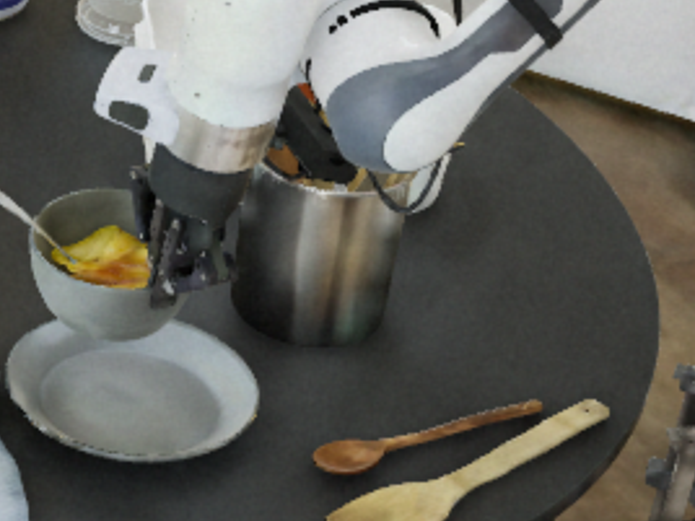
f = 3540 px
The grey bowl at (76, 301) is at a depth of 2.7 meters.
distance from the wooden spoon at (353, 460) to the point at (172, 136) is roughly 0.4 meters
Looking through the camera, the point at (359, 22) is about 2.5 meters away.
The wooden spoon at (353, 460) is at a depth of 2.8 meters.
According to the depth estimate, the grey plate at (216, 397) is 2.8 meters from the camera.
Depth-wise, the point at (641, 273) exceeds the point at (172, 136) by 0.5 meters.
